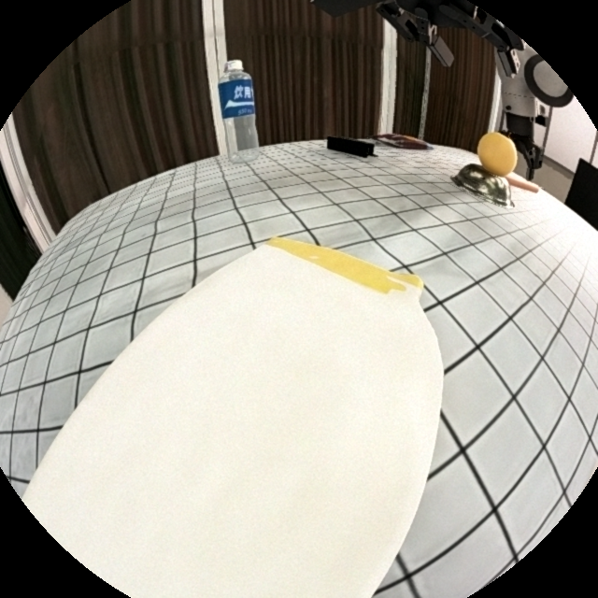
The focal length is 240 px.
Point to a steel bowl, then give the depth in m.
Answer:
(467, 177), 0.282 m

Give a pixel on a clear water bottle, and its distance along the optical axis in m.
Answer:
(234, 127), 0.325 m

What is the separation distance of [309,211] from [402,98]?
0.82 metres

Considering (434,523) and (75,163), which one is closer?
(434,523)

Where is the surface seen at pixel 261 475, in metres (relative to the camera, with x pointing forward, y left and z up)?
(0.037, 0.007, -0.034)

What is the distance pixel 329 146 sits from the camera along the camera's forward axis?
1.408 feet

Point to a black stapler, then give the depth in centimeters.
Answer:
(358, 145), 37.3 centimeters

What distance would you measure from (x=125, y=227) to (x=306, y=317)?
0.988 feet

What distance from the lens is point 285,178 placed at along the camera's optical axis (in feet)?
0.96

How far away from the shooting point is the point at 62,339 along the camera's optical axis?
120mm

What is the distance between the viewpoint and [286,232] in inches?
7.59

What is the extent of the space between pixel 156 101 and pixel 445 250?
0.64 meters

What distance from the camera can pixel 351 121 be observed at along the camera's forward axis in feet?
1.89

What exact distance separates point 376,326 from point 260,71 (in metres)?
0.68

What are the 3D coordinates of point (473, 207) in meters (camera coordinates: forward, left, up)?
(0.240, -0.234, 0.122)

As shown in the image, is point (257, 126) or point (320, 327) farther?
point (257, 126)

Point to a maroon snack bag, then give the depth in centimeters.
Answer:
(392, 142), 47.4 centimeters

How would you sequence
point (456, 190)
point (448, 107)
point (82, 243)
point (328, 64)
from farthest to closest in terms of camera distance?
1. point (448, 107)
2. point (328, 64)
3. point (456, 190)
4. point (82, 243)

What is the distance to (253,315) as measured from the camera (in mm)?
67

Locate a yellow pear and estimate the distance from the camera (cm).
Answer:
(499, 156), 22.2 cm

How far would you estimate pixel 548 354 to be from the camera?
0.307 ft

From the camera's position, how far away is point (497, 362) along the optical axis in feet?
0.32
